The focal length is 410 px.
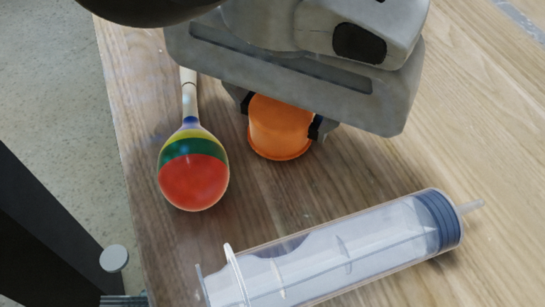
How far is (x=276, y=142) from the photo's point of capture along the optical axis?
1.137 ft

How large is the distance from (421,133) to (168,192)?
23.7cm

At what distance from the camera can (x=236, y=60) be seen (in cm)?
30.9

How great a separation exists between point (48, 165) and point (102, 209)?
285 millimetres

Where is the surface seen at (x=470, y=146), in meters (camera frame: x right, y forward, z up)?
(0.183, 0.377, 0.007)

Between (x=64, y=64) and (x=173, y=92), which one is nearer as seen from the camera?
(x=173, y=92)

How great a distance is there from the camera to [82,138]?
1.481 metres

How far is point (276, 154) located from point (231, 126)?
0.197ft

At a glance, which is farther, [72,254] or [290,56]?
[72,254]

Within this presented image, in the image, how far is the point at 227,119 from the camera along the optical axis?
399 mm

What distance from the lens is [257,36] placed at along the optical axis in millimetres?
245

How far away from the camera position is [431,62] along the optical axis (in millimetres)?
440

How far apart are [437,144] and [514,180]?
7.0 centimetres

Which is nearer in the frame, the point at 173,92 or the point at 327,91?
the point at 327,91

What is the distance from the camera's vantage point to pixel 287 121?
34.2cm

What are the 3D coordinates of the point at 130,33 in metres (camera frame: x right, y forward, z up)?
(-0.164, 0.474, 0.138)

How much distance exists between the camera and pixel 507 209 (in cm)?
34.0

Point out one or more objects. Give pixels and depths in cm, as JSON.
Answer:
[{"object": "maraca", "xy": [197, 153], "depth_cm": 30.7}, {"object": "syringe", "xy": [416, 229], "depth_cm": 27.9}]
